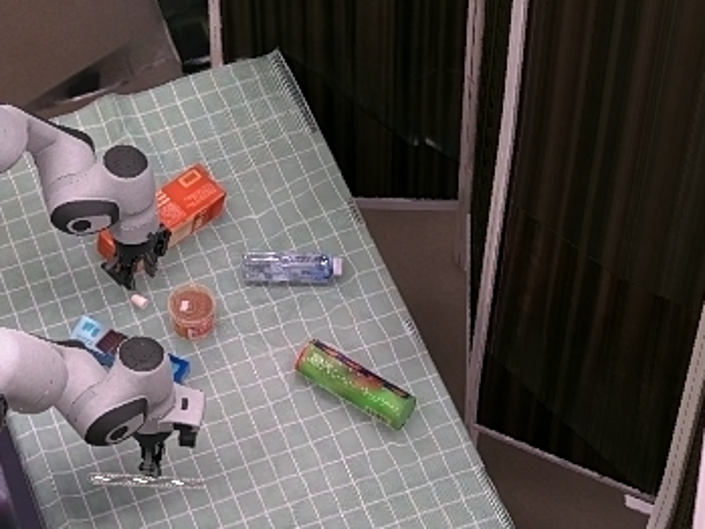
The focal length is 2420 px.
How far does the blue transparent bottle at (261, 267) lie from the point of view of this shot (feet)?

13.7 ft.

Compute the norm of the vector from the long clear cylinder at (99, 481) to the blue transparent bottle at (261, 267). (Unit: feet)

1.6 ft.

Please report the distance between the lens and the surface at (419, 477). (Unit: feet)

13.1 ft.

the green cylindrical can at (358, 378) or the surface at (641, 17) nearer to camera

The surface at (641, 17).

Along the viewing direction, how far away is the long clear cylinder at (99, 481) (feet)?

13.1 ft.

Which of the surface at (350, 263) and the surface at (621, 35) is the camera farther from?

The surface at (350, 263).

